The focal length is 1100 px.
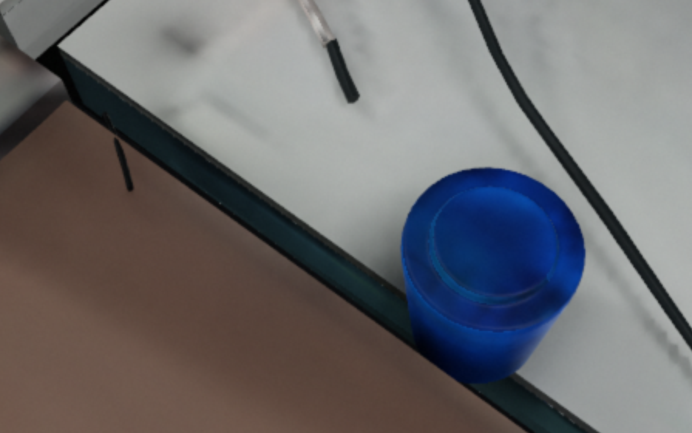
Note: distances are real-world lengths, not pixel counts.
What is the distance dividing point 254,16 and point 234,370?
4.27 inches

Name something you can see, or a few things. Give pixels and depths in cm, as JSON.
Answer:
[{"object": "blue cylinder", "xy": [481, 285], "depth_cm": 20.5}]

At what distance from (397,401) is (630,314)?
64 mm

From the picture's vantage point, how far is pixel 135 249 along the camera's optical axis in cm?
22.2

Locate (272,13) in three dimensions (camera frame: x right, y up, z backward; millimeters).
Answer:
(-18, 51, -284)

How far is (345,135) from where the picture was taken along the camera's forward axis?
265 millimetres

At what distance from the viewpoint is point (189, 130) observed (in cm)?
26.7

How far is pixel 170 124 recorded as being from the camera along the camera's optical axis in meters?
0.27

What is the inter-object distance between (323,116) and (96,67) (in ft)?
0.19

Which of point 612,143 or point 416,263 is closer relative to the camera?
point 416,263

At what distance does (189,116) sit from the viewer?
0.884 ft

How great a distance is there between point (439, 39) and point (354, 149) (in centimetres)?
3.8

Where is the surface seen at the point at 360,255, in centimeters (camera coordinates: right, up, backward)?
(0.3, -0.9, -24.9)

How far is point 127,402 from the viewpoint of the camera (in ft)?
0.68

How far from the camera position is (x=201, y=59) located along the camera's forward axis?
0.910 feet

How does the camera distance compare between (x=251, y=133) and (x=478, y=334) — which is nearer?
(x=478, y=334)

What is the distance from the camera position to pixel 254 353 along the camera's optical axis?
0.21m

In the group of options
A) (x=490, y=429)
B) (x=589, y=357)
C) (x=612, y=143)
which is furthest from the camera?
(x=612, y=143)
